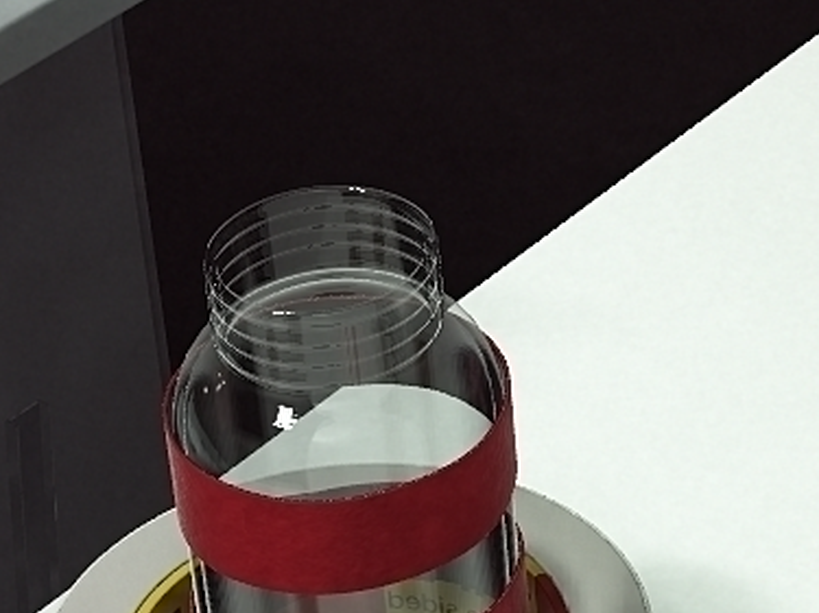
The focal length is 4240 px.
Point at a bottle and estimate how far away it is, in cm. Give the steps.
Position in the image: (350, 385)
Edge pixels: (177, 508), (517, 460)
Size in pixels = √((517 − 177)² + (508 − 460)²) = 343 px
Actual size ≈ 6.1 cm
Distance = focal length × actual size ÷ size in pixels = 4240 × 6.1 ÷ 343 = 75.4 cm
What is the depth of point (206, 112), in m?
2.446
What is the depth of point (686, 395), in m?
0.904
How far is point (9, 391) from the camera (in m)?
1.316
